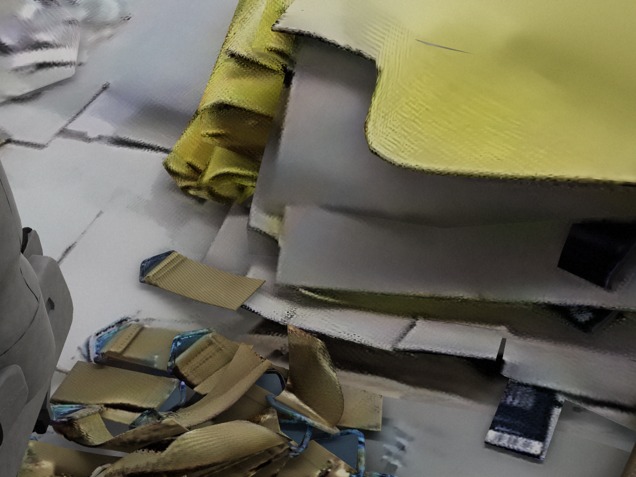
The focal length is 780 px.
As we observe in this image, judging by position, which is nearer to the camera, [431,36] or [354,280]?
[354,280]

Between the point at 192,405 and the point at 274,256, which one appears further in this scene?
the point at 274,256

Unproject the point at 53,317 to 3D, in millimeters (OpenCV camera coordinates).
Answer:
(-167, 50, 492)

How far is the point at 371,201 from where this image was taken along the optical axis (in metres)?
0.633

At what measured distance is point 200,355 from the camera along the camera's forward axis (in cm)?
57.6

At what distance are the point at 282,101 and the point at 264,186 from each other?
80 millimetres

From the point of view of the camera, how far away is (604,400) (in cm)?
56.0

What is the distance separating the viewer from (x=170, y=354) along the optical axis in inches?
22.92

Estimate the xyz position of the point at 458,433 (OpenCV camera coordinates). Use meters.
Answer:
(0.098, 0.136, 0.544)

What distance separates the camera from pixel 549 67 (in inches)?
26.13

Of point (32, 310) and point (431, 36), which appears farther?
point (431, 36)

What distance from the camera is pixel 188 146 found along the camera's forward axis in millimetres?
777

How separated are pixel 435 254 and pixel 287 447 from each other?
0.188 m

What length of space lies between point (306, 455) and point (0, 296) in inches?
9.61

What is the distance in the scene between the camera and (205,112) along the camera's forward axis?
0.738 metres

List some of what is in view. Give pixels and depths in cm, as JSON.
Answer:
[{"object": "tan webbing strap", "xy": [237, 289], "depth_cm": 62.4}]

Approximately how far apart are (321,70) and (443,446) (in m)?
0.333

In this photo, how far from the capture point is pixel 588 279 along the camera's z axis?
561 mm
